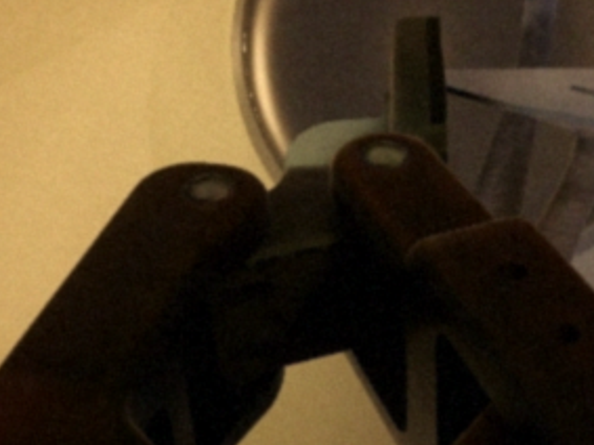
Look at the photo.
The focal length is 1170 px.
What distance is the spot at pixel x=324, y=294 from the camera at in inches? 4.9 inches
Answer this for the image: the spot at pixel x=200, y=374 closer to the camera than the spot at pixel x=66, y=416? Nope
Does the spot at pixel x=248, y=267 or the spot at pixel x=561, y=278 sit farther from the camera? The spot at pixel x=248, y=267
